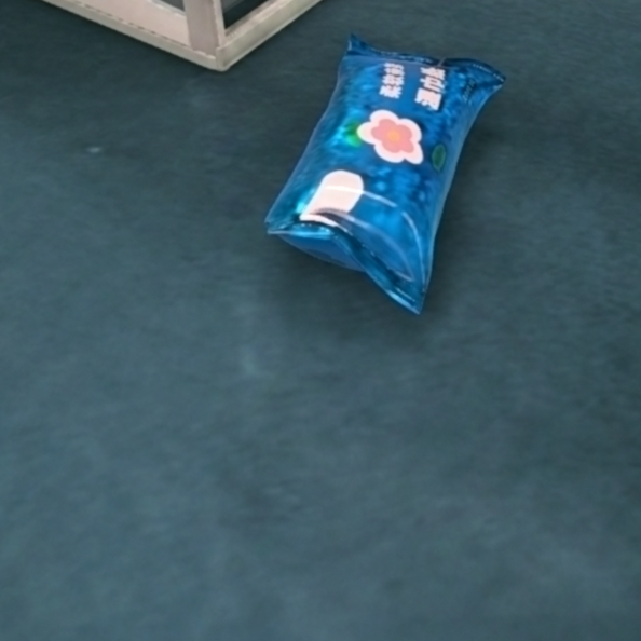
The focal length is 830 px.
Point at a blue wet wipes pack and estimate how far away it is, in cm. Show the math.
Location: (397, 150)
Opposite edges: (316, 126), (449, 187)
Size in the image = √((449 − 316)² + (187 − 126)²) = 146 px
True size ≈ 5.0 cm
Depth = focal length × true size ÷ size in the image = 830 × 5.0 ÷ 146 = 28.4 cm
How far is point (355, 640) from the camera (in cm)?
18.7
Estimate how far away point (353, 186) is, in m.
0.248
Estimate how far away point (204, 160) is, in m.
0.311
